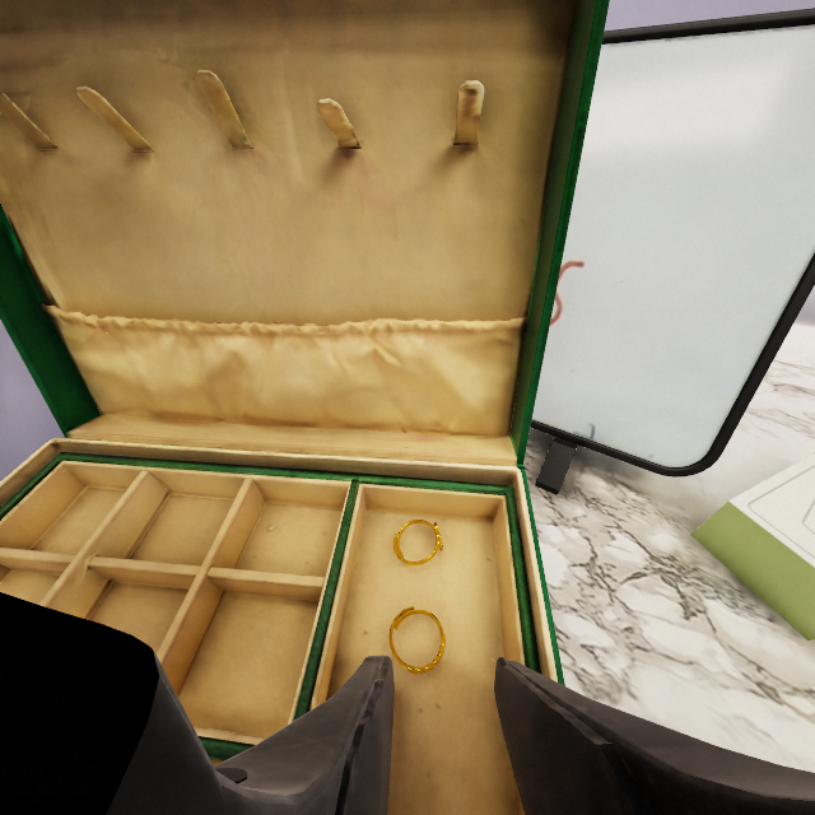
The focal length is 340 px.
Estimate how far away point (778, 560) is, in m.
0.147
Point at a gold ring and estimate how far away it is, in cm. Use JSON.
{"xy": [420, 670], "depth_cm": 11.1}
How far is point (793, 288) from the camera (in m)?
0.155
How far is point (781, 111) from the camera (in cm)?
15.1
